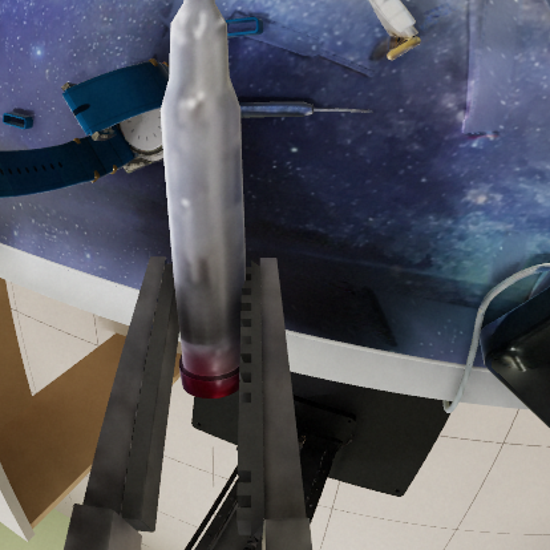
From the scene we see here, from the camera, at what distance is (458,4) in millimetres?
176

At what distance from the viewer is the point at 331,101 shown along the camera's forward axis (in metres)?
0.217

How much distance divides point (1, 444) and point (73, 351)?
2.231ft

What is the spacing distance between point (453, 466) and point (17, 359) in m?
1.251

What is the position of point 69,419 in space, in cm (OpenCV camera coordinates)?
(-51.7, 39.2, 102.7)

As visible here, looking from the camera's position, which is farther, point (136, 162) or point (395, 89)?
point (136, 162)

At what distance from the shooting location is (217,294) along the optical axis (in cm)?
8.5

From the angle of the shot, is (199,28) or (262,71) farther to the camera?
(262,71)

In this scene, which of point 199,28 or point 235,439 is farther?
point 235,439

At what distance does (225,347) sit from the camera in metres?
0.093

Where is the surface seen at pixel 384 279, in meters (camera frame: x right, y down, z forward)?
(0.062, 0.004, 0.247)

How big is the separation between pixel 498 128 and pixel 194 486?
1.762m

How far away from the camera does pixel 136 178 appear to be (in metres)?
0.275

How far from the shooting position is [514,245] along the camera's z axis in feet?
0.707

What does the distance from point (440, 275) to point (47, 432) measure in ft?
3.480

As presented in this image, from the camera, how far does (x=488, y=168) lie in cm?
20.5

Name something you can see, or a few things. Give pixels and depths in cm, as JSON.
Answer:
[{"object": "long silver cylinder", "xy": [203, 306], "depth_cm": 8.6}]

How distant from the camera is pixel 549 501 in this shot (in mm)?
1157
